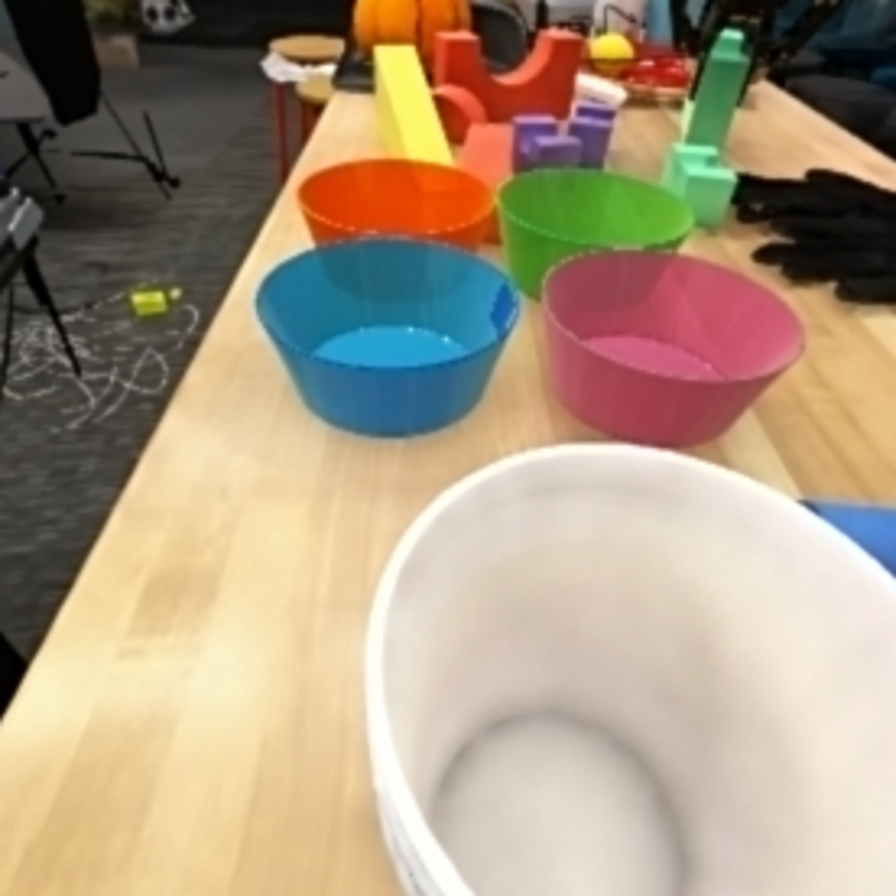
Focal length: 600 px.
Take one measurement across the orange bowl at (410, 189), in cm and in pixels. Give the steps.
Physical size ≈ 12.1 cm
Edge pixels: (295, 198), (493, 210)
Size in the image = √((493 - 295)² + (210 - 198)²) = 198 px
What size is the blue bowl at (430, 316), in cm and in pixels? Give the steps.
Physical size ≈ 9.8 cm
Edge pixels: (269, 337), (508, 337)
Size in the image = 508 - 269 = 239 px
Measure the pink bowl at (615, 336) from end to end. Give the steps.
Physical size ≈ 11.2 cm
Edge pixels: (546, 347), (805, 347)
Size in the image = 805 - 546 = 259 px
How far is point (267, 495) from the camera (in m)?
0.25
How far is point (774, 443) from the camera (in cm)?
28.6
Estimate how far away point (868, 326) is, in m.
0.37
